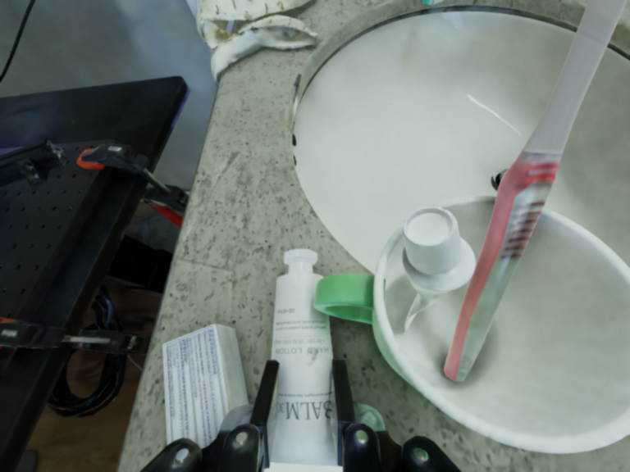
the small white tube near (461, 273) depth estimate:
7.9cm.
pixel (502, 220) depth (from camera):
8.2cm.
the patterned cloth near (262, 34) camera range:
30.9cm.
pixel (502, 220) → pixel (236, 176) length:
21.2cm.
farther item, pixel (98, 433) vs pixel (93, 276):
Pixel (98, 433).
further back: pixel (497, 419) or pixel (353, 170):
Pixel (353, 170).
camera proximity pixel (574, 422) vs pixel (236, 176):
Pixel (574, 422).
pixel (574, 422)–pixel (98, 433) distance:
144.0cm.
